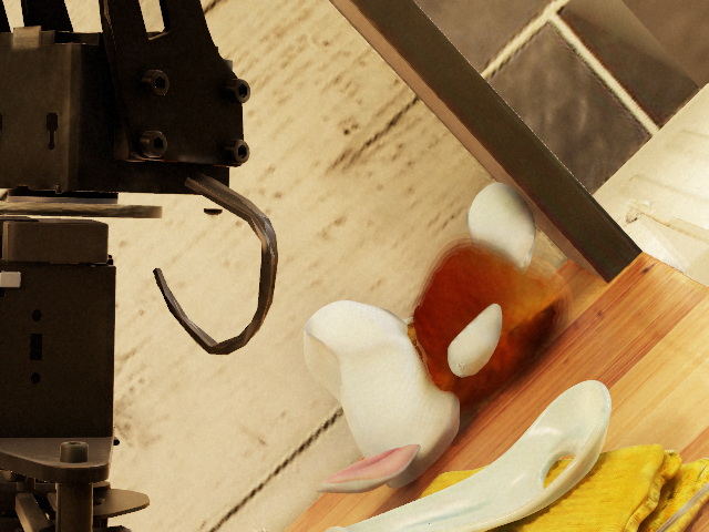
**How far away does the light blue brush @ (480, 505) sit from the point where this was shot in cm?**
39.6

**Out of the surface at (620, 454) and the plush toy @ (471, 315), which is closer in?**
surface at (620, 454)

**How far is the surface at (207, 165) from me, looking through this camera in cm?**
40.9

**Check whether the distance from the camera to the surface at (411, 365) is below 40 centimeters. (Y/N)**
N.

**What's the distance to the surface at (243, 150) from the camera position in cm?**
40.6

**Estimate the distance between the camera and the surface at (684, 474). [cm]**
36.3

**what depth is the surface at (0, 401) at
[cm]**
38.0

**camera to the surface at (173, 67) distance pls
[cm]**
39.1

